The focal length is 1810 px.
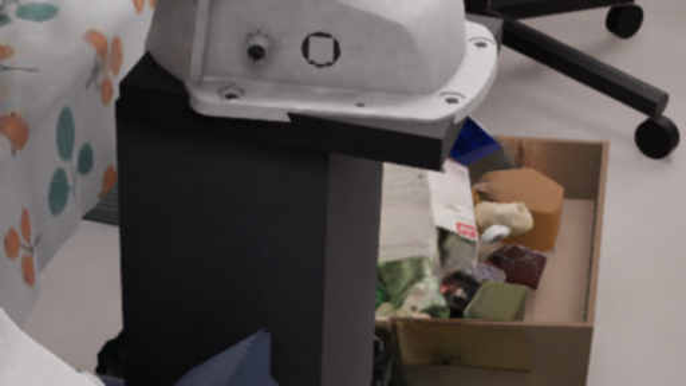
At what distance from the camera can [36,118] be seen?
1117 millimetres

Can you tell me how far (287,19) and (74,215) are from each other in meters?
0.22

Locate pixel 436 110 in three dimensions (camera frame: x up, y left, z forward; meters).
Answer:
(0.049, -0.056, 1.083)

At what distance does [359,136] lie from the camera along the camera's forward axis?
107.4cm

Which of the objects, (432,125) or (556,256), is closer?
(432,125)

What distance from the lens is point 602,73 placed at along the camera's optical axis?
2448 mm

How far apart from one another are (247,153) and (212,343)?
15.2 cm

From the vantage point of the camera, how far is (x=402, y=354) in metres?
1.64

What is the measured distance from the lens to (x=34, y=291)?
1.12m

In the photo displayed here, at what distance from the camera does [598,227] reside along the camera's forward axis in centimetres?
179.2

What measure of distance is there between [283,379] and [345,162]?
0.519 feet

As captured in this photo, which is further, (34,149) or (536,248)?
(536,248)

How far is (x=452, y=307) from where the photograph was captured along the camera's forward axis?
171.4 cm

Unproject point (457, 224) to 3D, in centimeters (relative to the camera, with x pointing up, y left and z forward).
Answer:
(-3.0, -11.1, 175.0)

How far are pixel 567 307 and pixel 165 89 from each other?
78.9 centimetres

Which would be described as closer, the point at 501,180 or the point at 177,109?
the point at 177,109

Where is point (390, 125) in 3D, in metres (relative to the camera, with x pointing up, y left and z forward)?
(0.040, -0.028, 1.071)

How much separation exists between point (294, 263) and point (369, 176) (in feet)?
0.34

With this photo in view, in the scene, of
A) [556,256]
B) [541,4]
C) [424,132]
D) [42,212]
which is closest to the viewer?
[424,132]

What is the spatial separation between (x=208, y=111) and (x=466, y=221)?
703 millimetres

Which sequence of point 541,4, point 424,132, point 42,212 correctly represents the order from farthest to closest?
point 541,4 → point 42,212 → point 424,132

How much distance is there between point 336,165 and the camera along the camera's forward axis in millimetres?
1129

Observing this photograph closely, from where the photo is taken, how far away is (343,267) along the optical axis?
1.20 m
